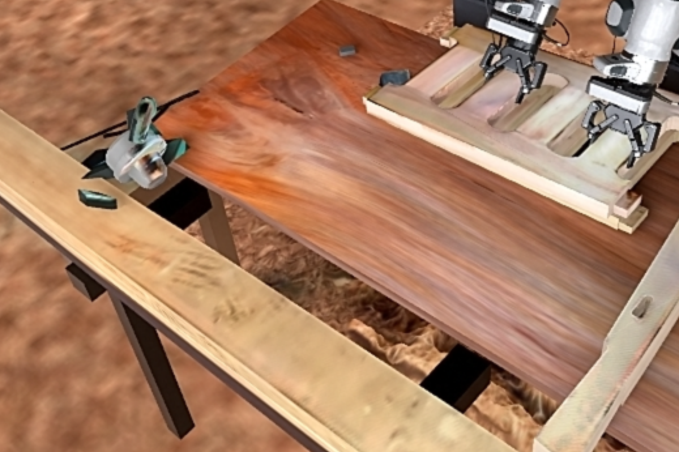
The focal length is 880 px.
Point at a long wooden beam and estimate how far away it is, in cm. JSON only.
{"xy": [302, 359], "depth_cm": 163.8}
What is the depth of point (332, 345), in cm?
164.5
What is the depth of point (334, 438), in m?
1.534
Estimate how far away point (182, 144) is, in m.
2.127
